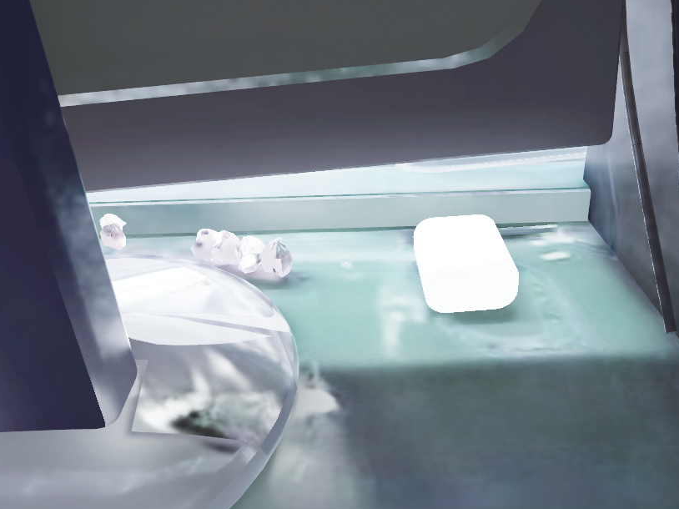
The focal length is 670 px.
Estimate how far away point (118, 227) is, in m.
0.329
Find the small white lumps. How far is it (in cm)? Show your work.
Position in the image: (218, 247)
Opposite edges: (240, 270), (244, 236)
Apparent size = √((244 - 240)² + (270 - 236)²) = 34 px
Actual size ≈ 1.6 cm
Depth = focal length × actual size / apparent size = 670 × 1.6 / 34 = 31.5 cm
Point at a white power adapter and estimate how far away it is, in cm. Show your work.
Position in the image: (473, 254)
Opposite edges: (418, 266), (512, 259)
Apparent size = √((512 - 418)² + (266 - 259)²) = 94 px
Actual size ≈ 4.1 cm
Depth = focal length × actual size / apparent size = 670 × 4.1 / 94 = 29.2 cm
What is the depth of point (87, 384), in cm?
19.6
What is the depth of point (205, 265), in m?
0.308
